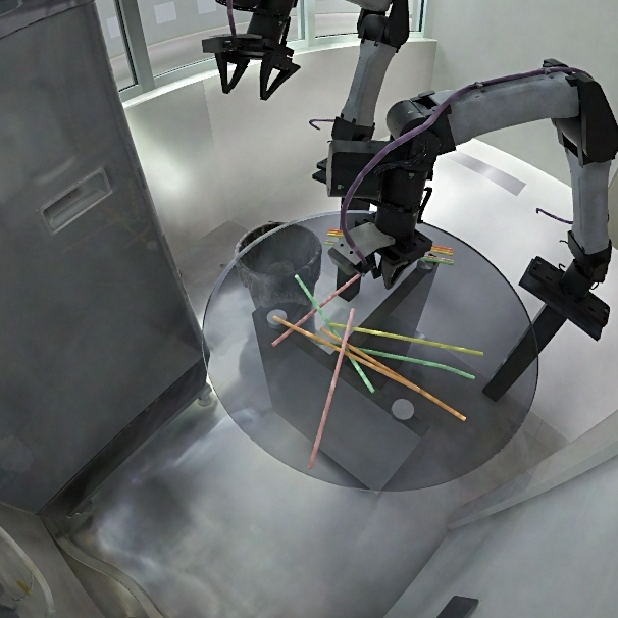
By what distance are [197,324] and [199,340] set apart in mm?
42

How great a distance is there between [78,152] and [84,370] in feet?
1.187

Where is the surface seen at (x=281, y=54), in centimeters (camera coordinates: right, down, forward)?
(-3.8, -39.5, 47.0)

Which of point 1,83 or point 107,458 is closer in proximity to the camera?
point 1,83

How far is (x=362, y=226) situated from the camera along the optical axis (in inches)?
19.68

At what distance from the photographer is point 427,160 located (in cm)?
37.9

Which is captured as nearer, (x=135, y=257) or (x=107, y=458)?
(x=135, y=257)

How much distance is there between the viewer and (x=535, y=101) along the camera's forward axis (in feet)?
1.076

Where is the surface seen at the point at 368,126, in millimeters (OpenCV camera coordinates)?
(131, -407, 738)

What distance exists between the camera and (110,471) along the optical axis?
28.05 inches

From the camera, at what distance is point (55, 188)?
36.8cm

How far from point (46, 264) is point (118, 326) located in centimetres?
18.9

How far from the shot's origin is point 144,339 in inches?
24.74

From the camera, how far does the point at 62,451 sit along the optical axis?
0.559 metres

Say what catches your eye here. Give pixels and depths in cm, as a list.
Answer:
- ribbed hose (158, 617): 53.7 cm

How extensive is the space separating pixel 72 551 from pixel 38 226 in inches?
31.75

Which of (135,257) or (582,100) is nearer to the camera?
(582,100)

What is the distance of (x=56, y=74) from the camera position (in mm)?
290
